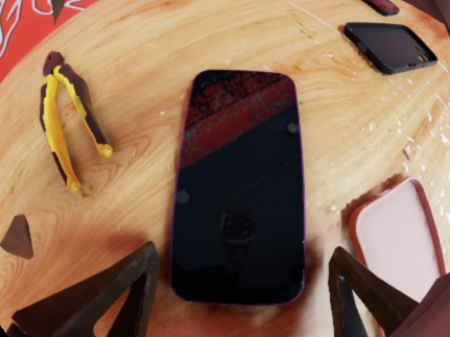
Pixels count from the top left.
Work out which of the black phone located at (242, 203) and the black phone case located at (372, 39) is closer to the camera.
the black phone

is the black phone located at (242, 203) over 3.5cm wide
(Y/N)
Y

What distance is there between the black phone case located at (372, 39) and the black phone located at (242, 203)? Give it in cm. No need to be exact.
22cm

